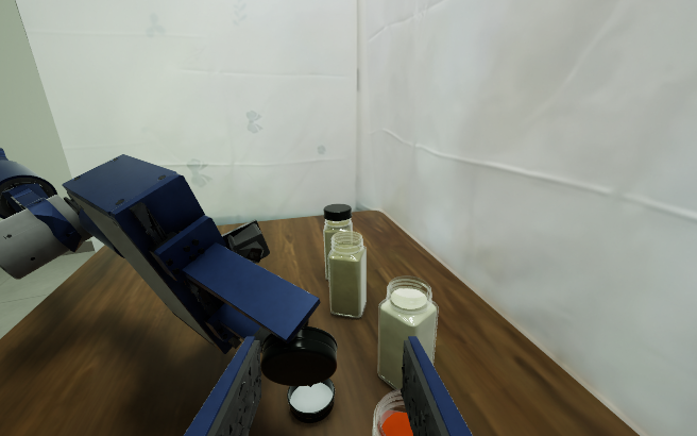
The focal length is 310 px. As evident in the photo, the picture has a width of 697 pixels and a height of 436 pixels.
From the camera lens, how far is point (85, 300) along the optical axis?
1.377ft

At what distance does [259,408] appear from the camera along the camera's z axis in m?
0.269

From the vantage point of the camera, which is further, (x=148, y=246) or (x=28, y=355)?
(x=28, y=355)

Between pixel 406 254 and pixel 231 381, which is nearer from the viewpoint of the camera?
pixel 231 381

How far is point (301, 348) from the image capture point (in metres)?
0.150

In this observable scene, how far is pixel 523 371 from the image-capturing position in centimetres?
30.5

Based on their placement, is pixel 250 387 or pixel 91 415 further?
pixel 91 415

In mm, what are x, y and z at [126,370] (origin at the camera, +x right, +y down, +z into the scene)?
(-226, 154, 307)

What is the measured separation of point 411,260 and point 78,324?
18.37 inches

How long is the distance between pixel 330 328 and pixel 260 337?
17.3cm

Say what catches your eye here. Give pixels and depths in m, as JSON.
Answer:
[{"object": "clear spice jar", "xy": [347, 250], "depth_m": 0.350}]

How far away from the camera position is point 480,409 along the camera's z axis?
0.268 meters

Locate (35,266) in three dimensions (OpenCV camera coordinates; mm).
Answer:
(-300, 46, 284)

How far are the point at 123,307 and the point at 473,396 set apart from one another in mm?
431

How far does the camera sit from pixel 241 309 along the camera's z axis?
161 mm

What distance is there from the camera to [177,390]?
286mm

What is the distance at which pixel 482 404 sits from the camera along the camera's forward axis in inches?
10.75

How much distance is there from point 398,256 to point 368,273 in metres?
0.077
